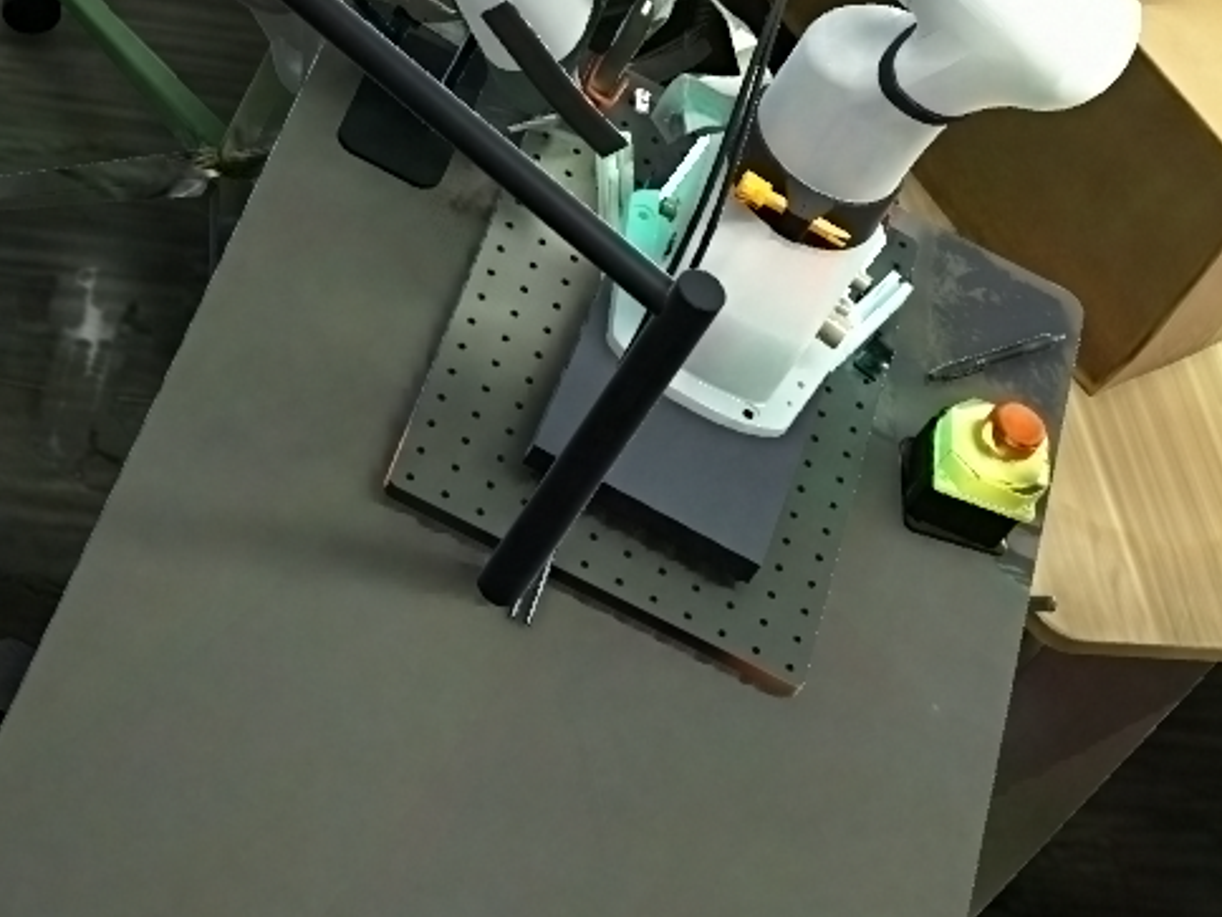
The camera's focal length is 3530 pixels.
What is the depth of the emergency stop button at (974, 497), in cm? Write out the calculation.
True size ≈ 10.6 cm
Opposite edges: (974, 399), (974, 550)
Apparent size = 550 − 399 = 151 px
Distance = focal length × true size ÷ apparent size = 3530 × 10.6 ÷ 151 = 247.8 cm
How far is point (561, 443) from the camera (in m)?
2.310
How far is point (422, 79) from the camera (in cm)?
209.4
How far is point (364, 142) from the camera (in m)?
2.476
